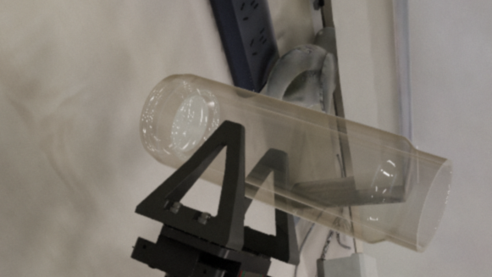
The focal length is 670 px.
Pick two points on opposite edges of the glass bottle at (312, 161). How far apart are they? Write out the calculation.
Actual size ≈ 20.8 cm
Edge pixels: (146, 99), (444, 211)
Apparent size = sqrt((444 - 146)^2 + (211 - 99)^2) = 318 px
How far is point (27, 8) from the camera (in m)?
0.41
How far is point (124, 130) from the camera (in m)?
0.52
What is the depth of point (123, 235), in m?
0.56
